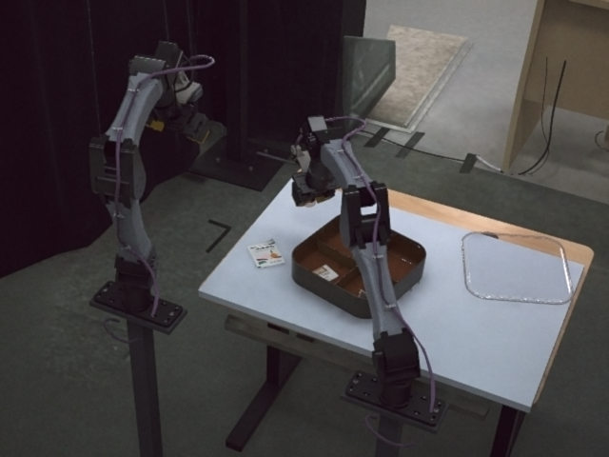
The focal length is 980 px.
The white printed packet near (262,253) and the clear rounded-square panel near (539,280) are 0.67 meters apart.
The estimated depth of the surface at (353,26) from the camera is 3.60 meters.
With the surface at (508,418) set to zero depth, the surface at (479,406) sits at -0.38 meters.
